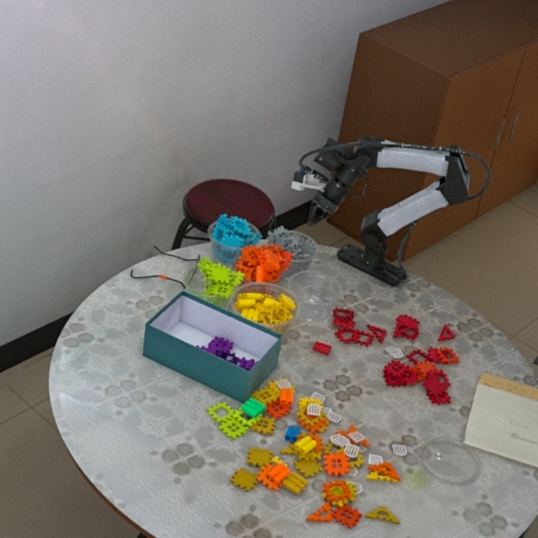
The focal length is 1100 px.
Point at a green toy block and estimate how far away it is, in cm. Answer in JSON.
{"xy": [257, 407], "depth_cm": 248.7}
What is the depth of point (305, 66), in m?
3.975
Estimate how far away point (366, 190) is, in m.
4.315
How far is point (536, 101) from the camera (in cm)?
450.2
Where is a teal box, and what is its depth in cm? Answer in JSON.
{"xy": [175, 321], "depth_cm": 271.4}
